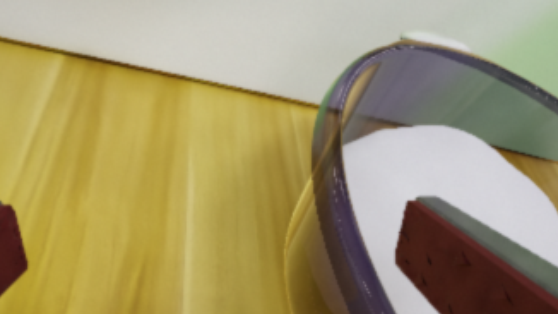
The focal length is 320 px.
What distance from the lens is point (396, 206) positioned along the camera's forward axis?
8.60 inches

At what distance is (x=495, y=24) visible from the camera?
17.52 inches

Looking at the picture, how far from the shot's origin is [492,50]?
0.47 metres

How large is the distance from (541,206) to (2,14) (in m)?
0.55

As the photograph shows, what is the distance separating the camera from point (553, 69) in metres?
0.51

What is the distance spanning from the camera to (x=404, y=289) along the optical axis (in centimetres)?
17.1

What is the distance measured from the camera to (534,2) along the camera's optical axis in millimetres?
437

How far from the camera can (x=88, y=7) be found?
0.31 m

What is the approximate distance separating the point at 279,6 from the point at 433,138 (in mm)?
208

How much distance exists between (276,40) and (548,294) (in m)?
0.38

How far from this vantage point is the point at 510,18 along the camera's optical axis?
1.455 feet

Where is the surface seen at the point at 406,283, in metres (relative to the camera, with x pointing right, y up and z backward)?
(0.063, -0.070, -0.173)

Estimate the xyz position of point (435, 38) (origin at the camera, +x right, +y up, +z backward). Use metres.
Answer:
(0.131, 0.099, -0.323)

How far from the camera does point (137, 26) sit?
0.34 meters

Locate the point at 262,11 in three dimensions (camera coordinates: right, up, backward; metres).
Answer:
(-0.026, 0.149, -0.363)

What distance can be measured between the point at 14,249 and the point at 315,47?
386mm
